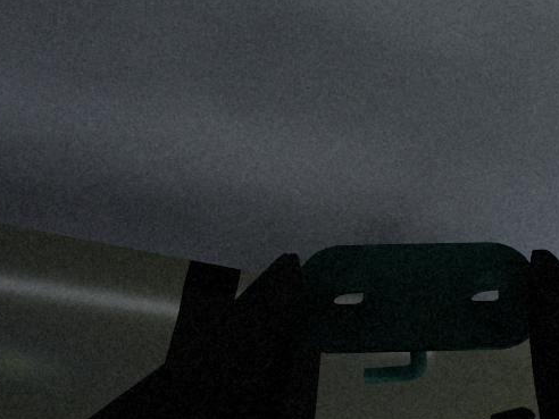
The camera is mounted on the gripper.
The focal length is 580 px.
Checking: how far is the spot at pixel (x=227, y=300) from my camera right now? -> Around 24.2 in.
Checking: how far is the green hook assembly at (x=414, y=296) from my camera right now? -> Around 4.2 in.
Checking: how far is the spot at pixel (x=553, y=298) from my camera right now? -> Around 3.3 in.
